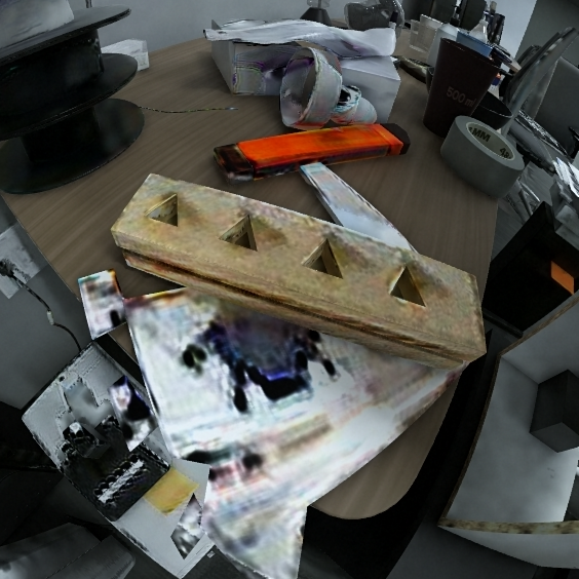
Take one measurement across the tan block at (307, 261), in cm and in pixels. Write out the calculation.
True size ≈ 6.4 cm
Endpoints: (288, 322), (322, 219)
Apparent size = √((322 - 288)² + (322 - 219)²) = 108 px
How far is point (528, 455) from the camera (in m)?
0.31
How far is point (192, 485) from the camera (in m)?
0.39
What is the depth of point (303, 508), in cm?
12.8
